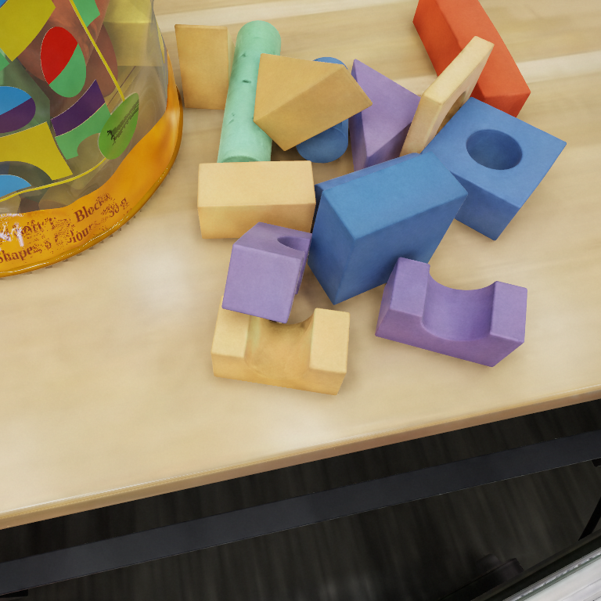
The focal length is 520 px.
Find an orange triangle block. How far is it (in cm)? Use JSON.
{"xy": [307, 96], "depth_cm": 33.9}
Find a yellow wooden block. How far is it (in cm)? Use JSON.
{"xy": [257, 342], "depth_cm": 30.8}
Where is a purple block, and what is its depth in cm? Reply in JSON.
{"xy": [275, 285], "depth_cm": 27.1}
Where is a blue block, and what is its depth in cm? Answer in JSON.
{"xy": [404, 205], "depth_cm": 28.4}
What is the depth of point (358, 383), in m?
0.315
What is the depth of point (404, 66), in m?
0.456
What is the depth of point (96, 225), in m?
0.355
